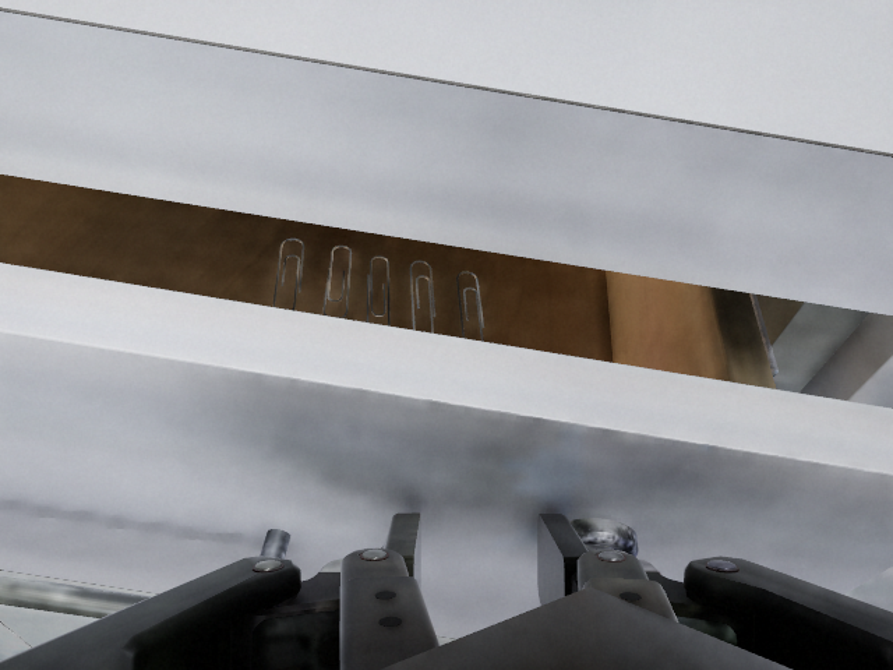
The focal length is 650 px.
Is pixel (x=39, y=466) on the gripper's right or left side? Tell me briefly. Going by the photo, left.
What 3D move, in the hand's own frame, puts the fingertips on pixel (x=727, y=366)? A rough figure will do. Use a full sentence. Move the gripper 0.07 m to the right, 0.05 m up and 0.01 m forward.
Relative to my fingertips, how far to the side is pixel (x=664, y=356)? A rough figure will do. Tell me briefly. About 0.07 m to the right.
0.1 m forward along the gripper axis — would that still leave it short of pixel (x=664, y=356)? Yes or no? No
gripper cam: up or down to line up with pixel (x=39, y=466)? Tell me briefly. It has to go up to point at pixel (x=39, y=466).
